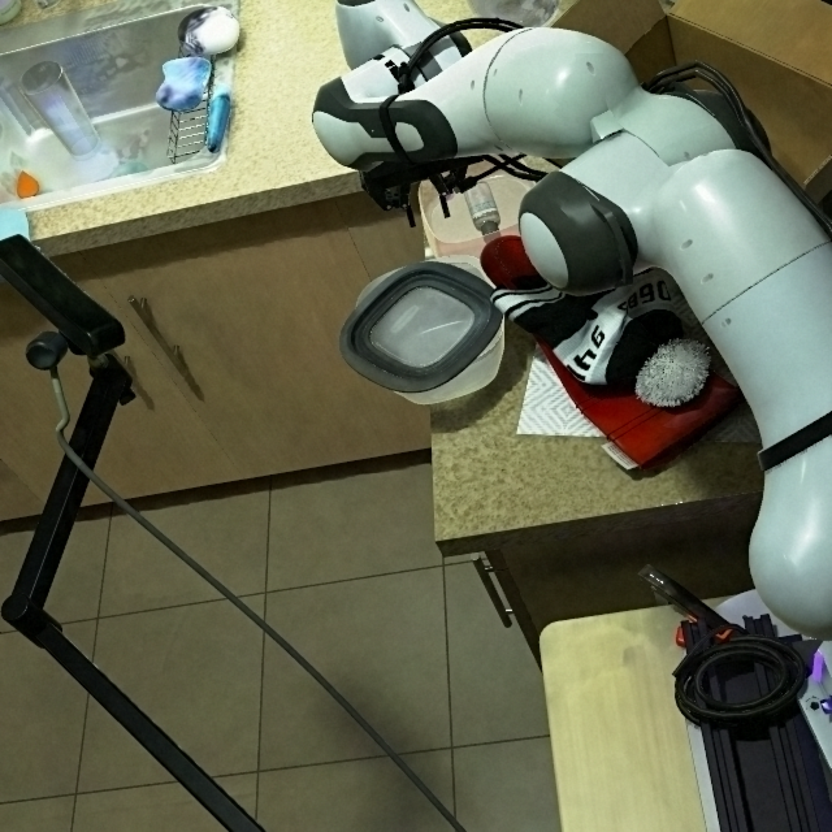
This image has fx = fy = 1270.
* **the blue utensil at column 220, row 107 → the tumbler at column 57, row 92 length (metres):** 0.4
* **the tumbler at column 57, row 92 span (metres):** 0.2
